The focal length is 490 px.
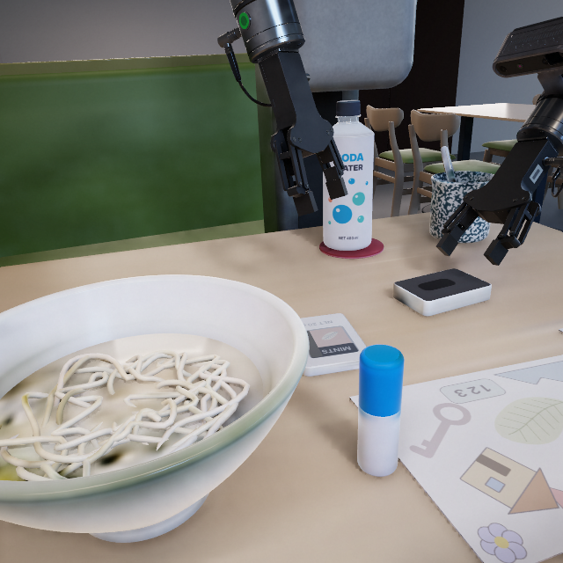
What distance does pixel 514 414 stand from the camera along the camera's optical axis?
346mm

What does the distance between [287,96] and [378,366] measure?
0.29m

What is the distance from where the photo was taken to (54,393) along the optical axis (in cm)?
27.9

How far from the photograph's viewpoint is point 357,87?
742 millimetres

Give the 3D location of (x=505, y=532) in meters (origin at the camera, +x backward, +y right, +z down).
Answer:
(-0.259, 0.119, 0.134)

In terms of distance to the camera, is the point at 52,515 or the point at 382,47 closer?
the point at 52,515

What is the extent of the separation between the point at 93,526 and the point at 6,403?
119 millimetres

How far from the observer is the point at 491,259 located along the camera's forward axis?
0.49 metres

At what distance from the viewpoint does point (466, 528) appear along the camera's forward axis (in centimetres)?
26.2

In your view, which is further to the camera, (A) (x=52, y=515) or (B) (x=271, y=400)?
(B) (x=271, y=400)

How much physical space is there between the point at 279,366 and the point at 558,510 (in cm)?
17.4

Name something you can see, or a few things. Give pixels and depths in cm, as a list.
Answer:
- blue-capped cylinder [369,459]: 29.6 cm
- red round coaster [360,253]: 66.2 cm

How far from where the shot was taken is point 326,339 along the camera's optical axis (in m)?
0.44

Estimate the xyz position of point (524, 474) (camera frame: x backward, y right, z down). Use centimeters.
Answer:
(-29.5, 14.8, 11.7)

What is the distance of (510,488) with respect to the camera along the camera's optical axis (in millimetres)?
286

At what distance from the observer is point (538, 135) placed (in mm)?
530

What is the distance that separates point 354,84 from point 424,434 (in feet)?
1.86
